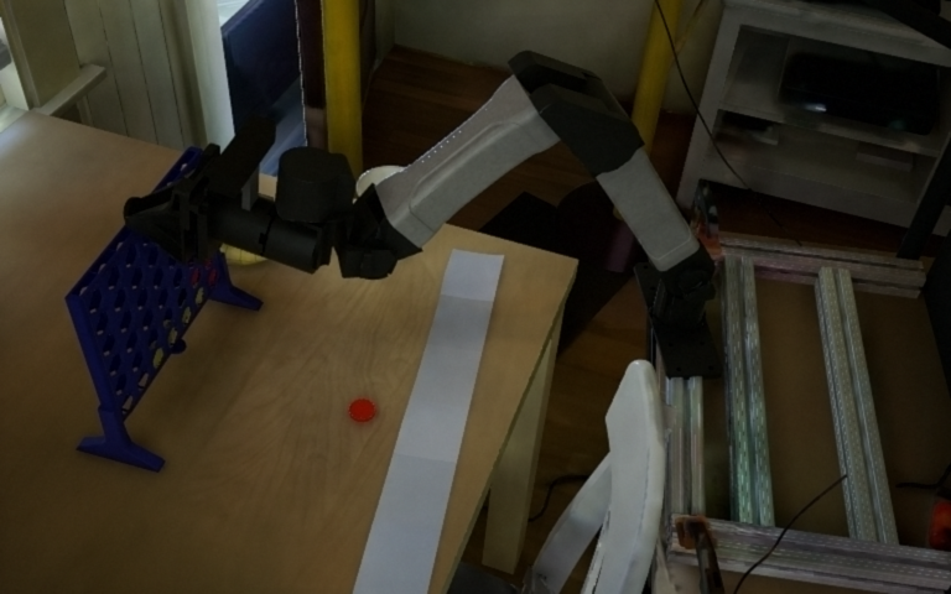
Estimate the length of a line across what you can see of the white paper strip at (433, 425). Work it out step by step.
True size ≈ 7.3 cm
Endpoints: (403, 417), (463, 434)
Apparent size = √((463 - 403)² + (434 - 417)²) = 62 px
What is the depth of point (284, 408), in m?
1.176
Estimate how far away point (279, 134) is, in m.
2.780
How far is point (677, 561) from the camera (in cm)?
106.3
